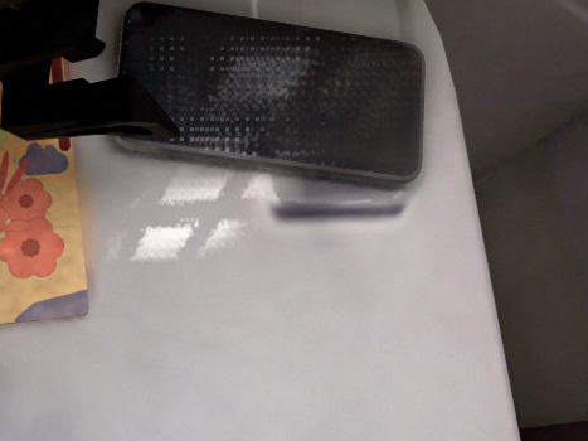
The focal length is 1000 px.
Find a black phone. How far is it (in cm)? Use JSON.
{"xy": [321, 107], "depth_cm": 55.3}
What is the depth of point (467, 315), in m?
0.551
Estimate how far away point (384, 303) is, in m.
0.546
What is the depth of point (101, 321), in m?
0.519
